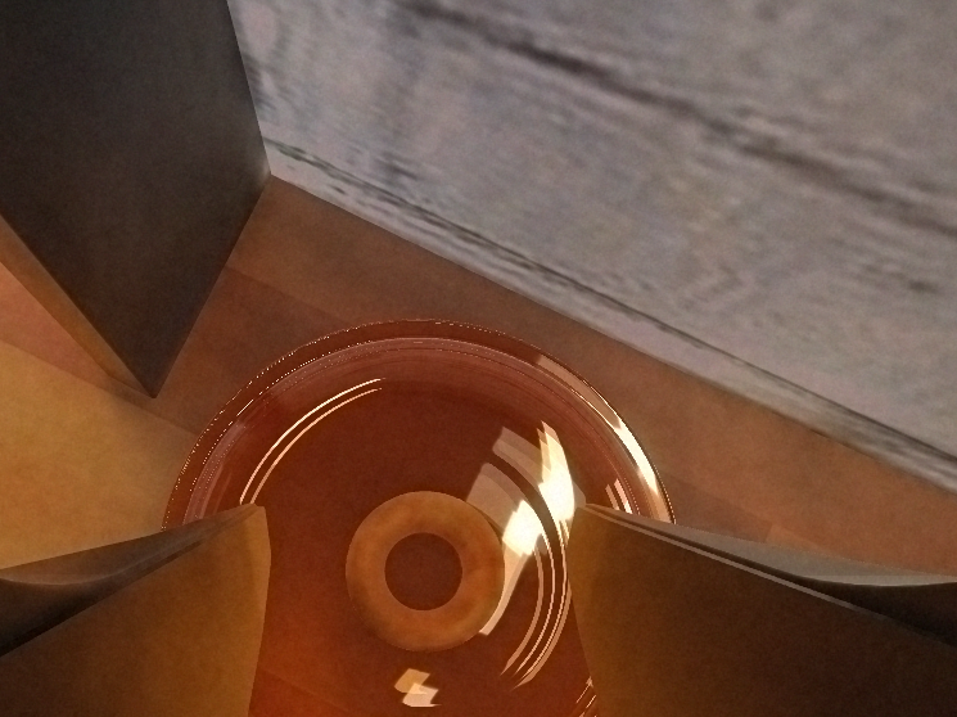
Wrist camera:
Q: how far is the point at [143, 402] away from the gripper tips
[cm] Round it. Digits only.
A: 6
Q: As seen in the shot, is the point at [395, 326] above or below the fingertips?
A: above
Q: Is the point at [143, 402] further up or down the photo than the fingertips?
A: up
